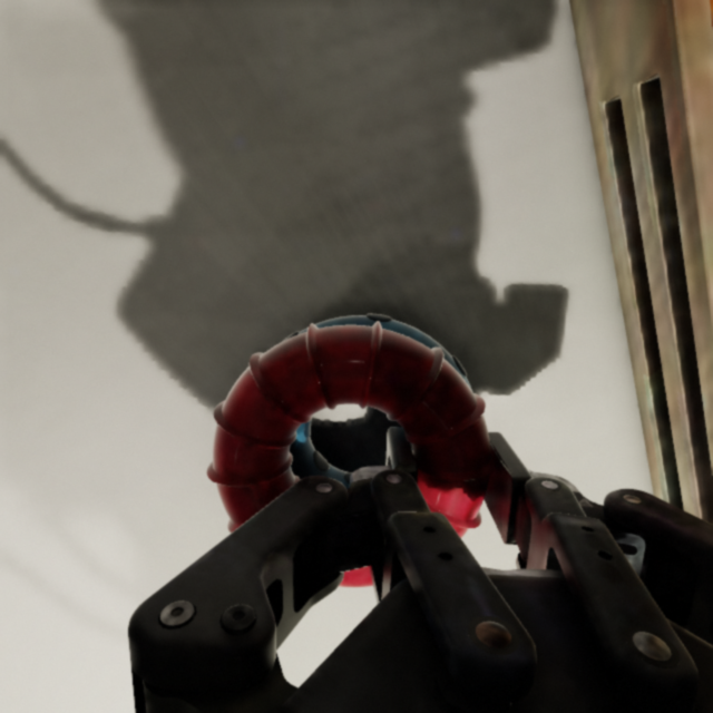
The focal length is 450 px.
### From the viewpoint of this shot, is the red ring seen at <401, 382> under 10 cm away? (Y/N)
N

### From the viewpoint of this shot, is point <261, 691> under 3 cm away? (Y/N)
N

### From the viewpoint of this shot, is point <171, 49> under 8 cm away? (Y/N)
N

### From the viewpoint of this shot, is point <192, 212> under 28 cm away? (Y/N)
Y

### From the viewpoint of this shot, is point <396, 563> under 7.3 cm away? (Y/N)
N

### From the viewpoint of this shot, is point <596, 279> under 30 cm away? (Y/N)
Y

